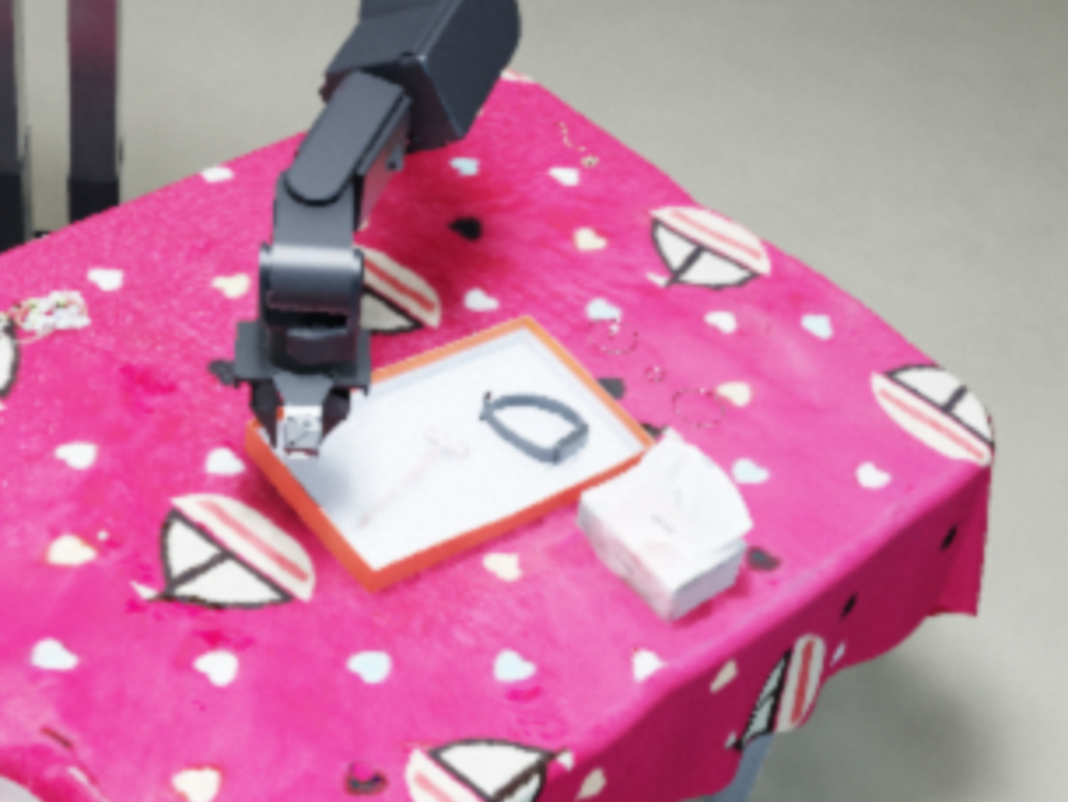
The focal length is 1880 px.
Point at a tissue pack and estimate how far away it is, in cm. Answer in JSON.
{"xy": [646, 537], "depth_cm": 152.9}
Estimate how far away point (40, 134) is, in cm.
288.5
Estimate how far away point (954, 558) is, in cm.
187.0
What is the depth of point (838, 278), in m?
3.055
